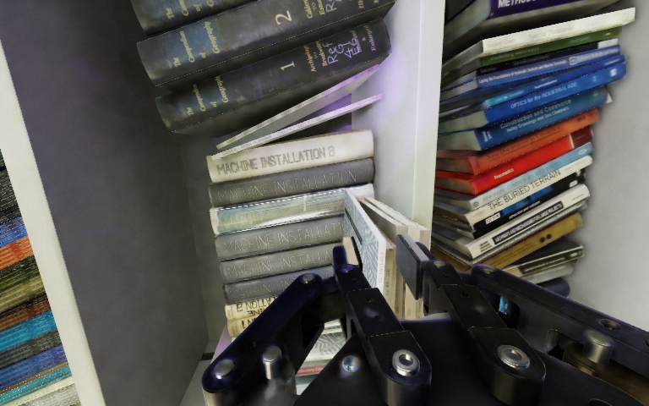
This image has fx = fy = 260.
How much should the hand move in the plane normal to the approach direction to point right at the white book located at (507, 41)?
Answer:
right 23.3 centimeters and up 20.1 centimeters
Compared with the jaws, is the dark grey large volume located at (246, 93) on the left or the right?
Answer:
left
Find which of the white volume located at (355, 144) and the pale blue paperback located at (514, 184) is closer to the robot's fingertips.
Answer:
the white volume
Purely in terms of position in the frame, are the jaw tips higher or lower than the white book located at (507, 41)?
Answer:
lower
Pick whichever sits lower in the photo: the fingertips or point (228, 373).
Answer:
point (228, 373)
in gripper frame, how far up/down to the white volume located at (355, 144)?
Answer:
up 5.8 centimeters
